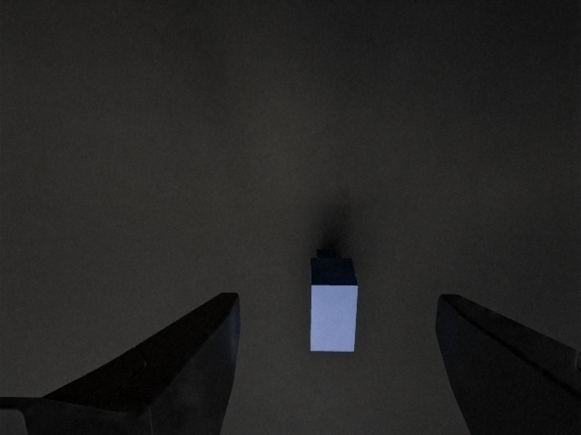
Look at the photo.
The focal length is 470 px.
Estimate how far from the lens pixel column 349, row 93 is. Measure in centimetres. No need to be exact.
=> I'd estimate 13 centimetres.
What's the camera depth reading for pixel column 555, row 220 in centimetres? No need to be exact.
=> 14 centimetres or so.
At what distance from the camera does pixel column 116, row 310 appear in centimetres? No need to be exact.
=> 16 centimetres, roughly.
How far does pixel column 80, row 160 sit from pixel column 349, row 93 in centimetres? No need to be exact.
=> Close to 8 centimetres.
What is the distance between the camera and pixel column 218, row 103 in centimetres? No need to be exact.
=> Around 13 centimetres.
